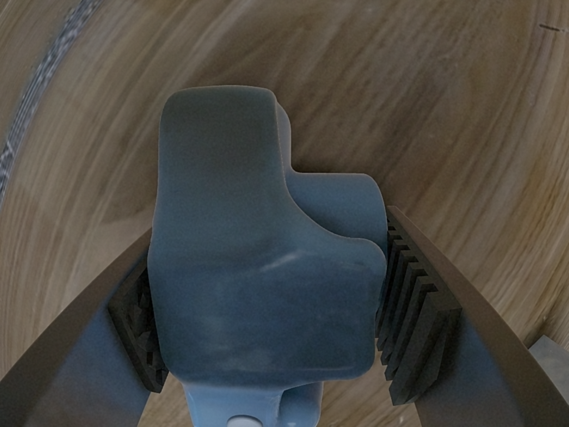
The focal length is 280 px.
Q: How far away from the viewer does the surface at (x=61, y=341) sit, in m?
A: 0.024 metres
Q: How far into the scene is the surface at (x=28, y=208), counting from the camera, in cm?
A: 9.8 centimetres
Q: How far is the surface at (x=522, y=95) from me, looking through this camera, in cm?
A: 8.5 centimetres
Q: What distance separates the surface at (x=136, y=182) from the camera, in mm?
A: 94 millimetres
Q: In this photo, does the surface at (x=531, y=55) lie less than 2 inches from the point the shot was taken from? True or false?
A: false
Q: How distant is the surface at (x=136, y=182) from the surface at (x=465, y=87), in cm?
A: 13.1 centimetres
